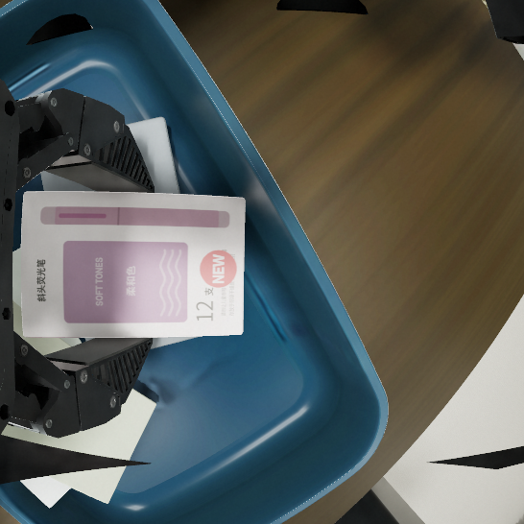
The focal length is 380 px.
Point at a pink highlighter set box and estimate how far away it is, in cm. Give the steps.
Location: (125, 273)
Edges: (133, 191), (133, 337)
Size in the image = 337 - 191 = 146 px
Physical size ≈ 7.5 cm
Depth = focal length × physical size / size in the image = 380 × 7.5 / 146 = 19.5 cm
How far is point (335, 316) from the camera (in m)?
0.199
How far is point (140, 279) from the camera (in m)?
0.185
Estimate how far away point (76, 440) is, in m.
0.189
